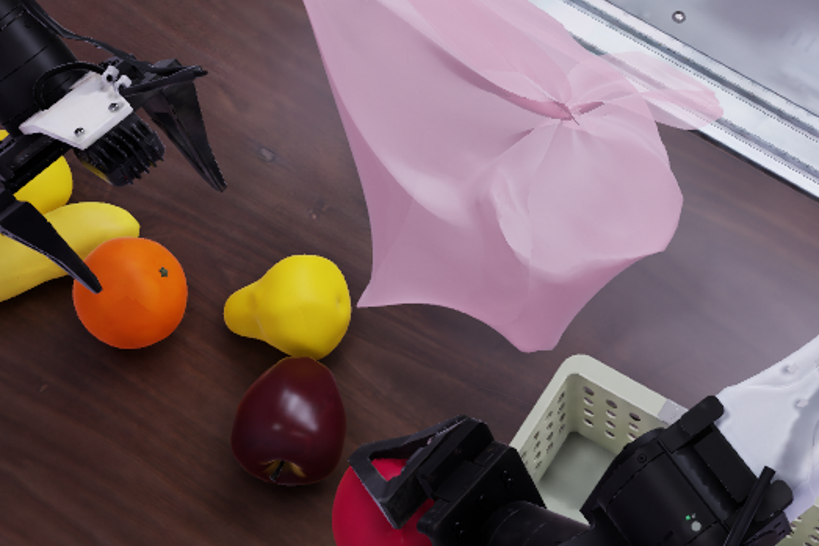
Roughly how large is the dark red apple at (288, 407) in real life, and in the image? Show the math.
True size ≈ 8.1 cm
Edge pixels: (288, 356), (288, 484)
Apparent size = 484 - 356 = 128 px
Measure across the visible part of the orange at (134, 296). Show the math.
True size ≈ 7.3 cm
Edge pixels: (90, 252), (171, 332)
Apparent size = sqrt((171 - 90)^2 + (332 - 252)^2) = 114 px
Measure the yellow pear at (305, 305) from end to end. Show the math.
True size ≈ 6.9 cm
Edge pixels: (252, 284), (349, 323)
Apparent size = sqrt((349 - 252)^2 + (323 - 284)^2) = 105 px
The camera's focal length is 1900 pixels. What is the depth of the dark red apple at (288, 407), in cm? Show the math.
Depth = focal length * true size / apparent size = 1900 * 8.1 / 128 = 120.2 cm
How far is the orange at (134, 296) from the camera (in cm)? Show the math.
Depth = focal length * true size / apparent size = 1900 * 7.3 / 114 = 121.7 cm
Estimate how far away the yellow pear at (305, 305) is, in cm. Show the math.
Depth = focal length * true size / apparent size = 1900 * 6.9 / 105 = 124.9 cm
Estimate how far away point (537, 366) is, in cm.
127.8
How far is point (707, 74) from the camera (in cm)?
141.3
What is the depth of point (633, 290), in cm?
131.1
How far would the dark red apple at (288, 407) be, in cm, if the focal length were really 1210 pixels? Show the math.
Depth = focal length * true size / apparent size = 1210 * 8.1 / 128 = 76.6 cm
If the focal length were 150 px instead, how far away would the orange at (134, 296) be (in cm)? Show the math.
Depth = focal length * true size / apparent size = 150 * 7.3 / 114 = 9.6 cm
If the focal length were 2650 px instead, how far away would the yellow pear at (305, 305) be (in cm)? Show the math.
Depth = focal length * true size / apparent size = 2650 * 6.9 / 105 = 174.1 cm
